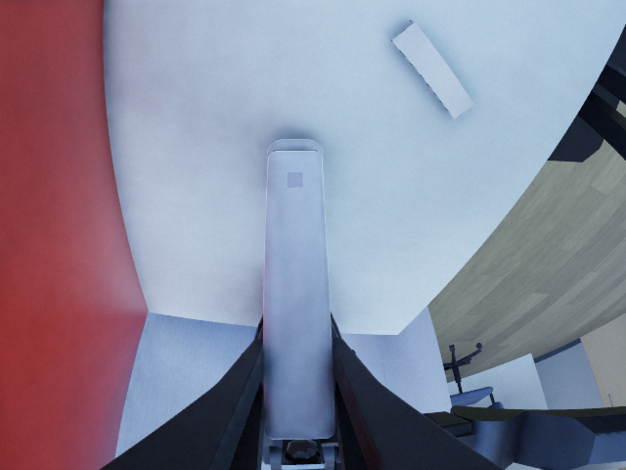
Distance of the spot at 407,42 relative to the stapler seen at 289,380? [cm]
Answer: Roughly 13.4 centimeters in a straight line.
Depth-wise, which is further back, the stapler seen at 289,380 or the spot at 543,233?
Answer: the spot at 543,233
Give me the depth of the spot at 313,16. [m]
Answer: About 0.109 meters.
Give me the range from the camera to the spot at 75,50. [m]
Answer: 0.086 meters or so.
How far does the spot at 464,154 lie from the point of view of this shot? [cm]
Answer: The depth is 16.2 centimeters.
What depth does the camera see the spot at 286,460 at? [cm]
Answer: About 15.3 centimeters from the camera.
